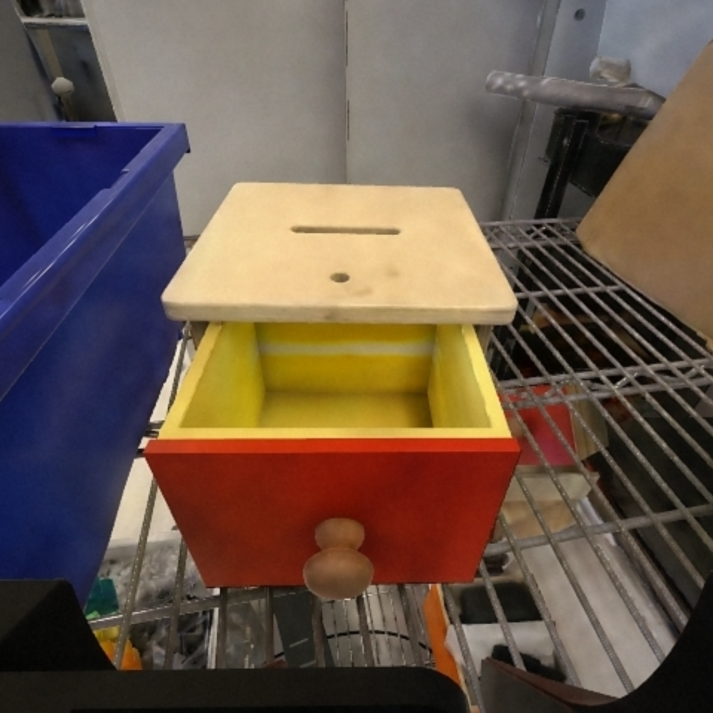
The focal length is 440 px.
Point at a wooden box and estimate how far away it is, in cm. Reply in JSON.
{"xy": [309, 471], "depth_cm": 14.1}
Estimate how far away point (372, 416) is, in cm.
26.4
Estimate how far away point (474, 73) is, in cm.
98.9
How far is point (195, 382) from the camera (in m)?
0.159
